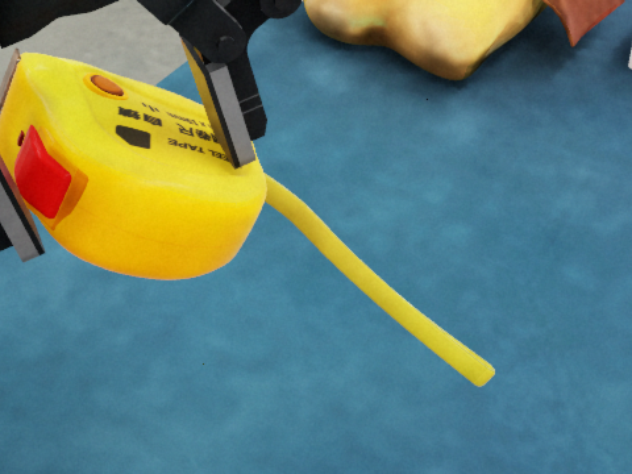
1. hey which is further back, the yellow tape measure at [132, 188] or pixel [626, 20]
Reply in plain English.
I think pixel [626, 20].
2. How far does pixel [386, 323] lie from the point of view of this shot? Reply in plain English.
22.0 inches or so.
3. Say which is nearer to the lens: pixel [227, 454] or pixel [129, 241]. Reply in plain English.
Pixel [129, 241] is nearer.
